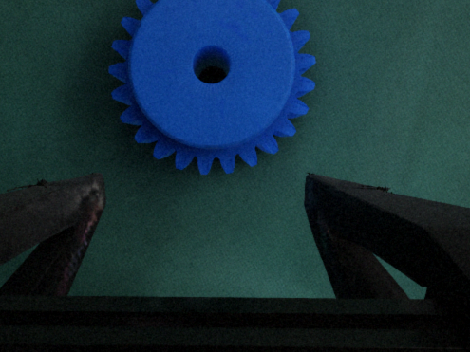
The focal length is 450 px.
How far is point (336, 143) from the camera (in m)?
0.207
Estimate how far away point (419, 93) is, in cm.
20.5
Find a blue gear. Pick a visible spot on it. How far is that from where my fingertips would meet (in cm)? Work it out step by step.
Where the fingertips would meet: at (204, 182), depth ≈ 15.2 cm
Blue gear: at (175, 91), depth ≈ 16.2 cm
Forward = object depth − fingertip depth = 16.2 − 15.2 = 1.0 cm
Right of the fingertips ≈ -1.1 cm
Down from the fingertips ≈ -3.2 cm
Total distance = √(forward² + right² + down²) = √(1.0² + (-1.1)² + (-3.2)²) = 3.5 cm
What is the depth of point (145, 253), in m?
0.210
